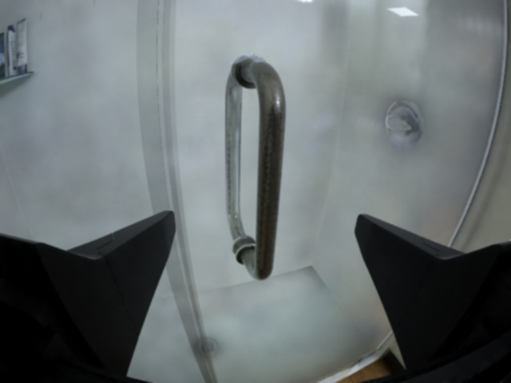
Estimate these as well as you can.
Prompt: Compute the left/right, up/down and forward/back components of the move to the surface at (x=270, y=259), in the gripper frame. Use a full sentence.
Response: In the gripper's frame, the offset from the fingertips to the surface at (x=270, y=259) is 0.9 cm to the right, 8.4 cm down and 8.4 cm forward.

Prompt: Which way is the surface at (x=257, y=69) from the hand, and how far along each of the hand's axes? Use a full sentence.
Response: Your fingertips get to the surface at (x=257, y=69) if you move the hand 0.3 cm to the left, 7.8 cm up and 8.4 cm forward.

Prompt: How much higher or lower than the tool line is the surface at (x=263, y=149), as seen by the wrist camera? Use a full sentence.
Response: Seen from the wrist camera, the surface at (x=263, y=149) sits off the gripper axis vertically, at 2.0 cm up.

